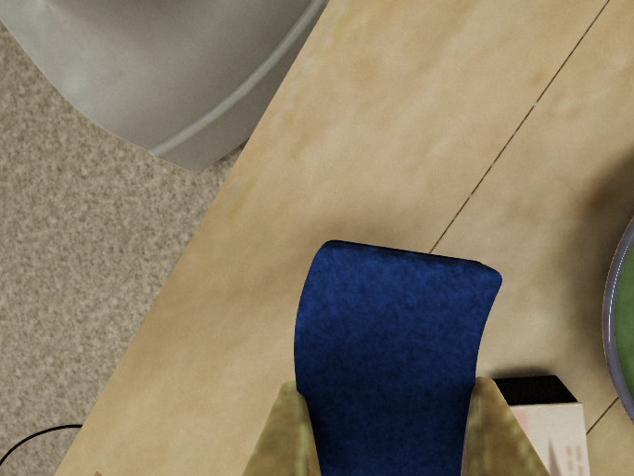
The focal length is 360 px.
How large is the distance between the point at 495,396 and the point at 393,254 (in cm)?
5.8

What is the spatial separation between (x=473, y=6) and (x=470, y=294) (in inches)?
7.74

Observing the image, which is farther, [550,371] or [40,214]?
[40,214]

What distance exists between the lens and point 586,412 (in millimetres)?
205

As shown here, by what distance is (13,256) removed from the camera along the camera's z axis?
951mm

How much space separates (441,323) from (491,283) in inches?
0.87

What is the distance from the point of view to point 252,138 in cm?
26.5

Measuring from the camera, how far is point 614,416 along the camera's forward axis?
0.20 meters

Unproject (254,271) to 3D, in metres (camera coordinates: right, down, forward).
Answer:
(-0.042, 0.025, 0.270)

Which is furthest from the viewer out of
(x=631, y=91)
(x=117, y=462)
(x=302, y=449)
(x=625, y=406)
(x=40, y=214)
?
(x=40, y=214)

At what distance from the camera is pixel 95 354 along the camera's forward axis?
0.90 meters

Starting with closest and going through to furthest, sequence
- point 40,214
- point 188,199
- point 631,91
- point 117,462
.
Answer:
1. point 631,91
2. point 117,462
3. point 188,199
4. point 40,214

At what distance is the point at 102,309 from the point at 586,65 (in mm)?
971

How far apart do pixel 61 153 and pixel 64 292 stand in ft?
1.01

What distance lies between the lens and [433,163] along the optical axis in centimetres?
22.8

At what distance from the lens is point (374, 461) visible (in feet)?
0.41

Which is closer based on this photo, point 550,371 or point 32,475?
point 550,371

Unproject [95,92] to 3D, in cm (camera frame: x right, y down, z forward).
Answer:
(-27.1, -18.3, 51.5)

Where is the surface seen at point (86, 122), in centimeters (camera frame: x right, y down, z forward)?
(-47.8, -24.4, 87.1)

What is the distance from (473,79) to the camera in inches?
8.58

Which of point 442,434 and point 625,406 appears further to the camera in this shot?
point 625,406

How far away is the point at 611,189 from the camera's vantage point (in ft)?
0.64

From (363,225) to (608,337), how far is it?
153 mm
